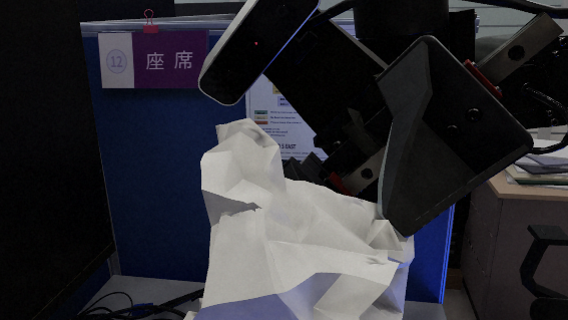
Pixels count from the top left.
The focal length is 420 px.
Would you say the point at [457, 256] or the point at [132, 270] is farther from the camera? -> the point at [457, 256]
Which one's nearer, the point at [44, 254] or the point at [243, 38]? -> the point at [243, 38]
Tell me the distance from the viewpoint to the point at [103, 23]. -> 63.2 cm
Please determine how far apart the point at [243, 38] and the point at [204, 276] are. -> 65.0 cm
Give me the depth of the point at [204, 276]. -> 76.5 cm
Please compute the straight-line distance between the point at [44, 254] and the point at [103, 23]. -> 38.4 cm
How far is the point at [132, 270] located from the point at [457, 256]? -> 151.9 cm
